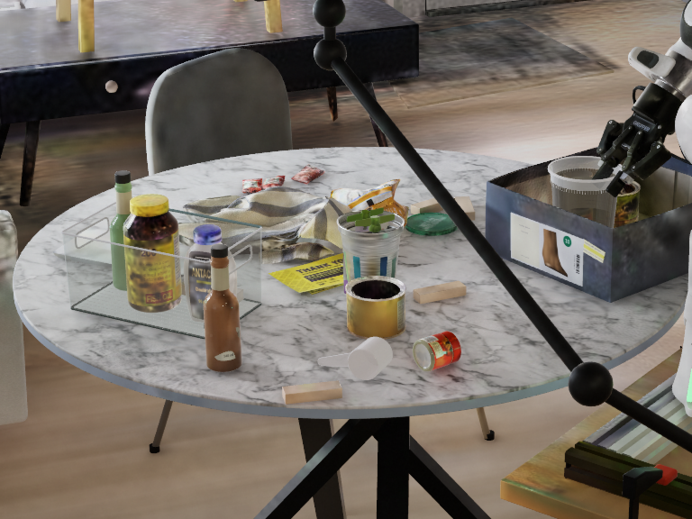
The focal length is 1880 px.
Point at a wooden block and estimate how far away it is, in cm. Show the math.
Pixel: (433, 294)
Endpoints: (413, 297), (466, 287)
Size in pixels = sqrt((466 - 413)^2 + (297 - 287)^2) = 54 px
Physical size ≈ 8.1 cm
Distance from the camera = focal length * physical size / size in pixels = 1880 * 8.1 / 54 = 282.0 cm
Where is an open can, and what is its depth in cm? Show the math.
Pixel: (377, 305)
Endpoints: (347, 307), (405, 307)
Size in pixels = 405 - 347 = 58 px
Physical size ≈ 8.2 cm
Distance from the camera = focal length * physical size / size in pixels = 1880 * 8.2 / 58 = 265.8 cm
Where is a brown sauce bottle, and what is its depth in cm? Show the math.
Pixel: (222, 339)
Endpoints: (218, 257), (224, 372)
Size in pixels = sqrt((224 - 218)^2 + (372 - 257)^2) = 115 px
Physical size ≈ 16.2 cm
Distance from the camera = focal length * physical size / size in pixels = 1880 * 16.2 / 115 = 264.8 cm
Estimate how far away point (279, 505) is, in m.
3.011
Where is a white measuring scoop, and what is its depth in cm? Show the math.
Pixel: (358, 361)
Endpoints: (352, 350), (364, 380)
Size in pixels = sqrt((364 - 352)^2 + (380 - 350)^2) = 32 px
Physical size ≈ 4.4 cm
Distance from the camera = focal length * physical size / size in pixels = 1880 * 4.4 / 32 = 258.5 cm
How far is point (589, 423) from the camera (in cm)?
246.3
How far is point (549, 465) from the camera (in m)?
2.359
